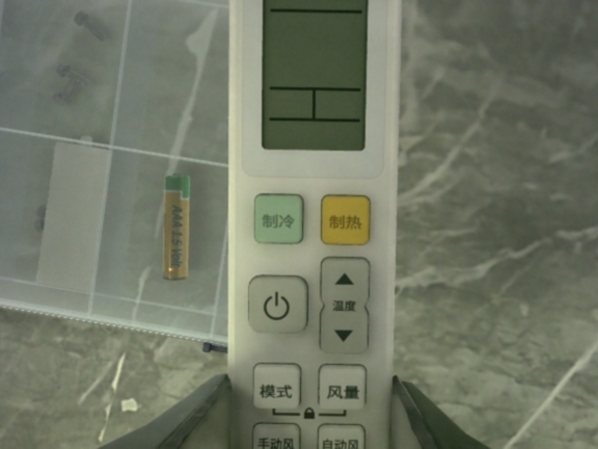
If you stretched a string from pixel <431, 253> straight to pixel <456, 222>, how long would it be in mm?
About 17 mm.

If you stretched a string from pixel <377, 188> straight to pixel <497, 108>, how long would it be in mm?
About 151 mm.

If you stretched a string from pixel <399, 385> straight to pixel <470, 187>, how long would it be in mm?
About 149 mm.

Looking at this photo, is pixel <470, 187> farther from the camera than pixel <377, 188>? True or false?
True.

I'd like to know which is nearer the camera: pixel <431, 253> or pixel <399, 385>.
Pixel <399, 385>.

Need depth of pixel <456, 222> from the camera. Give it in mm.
About 264 mm.

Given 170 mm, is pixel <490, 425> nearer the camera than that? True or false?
False.

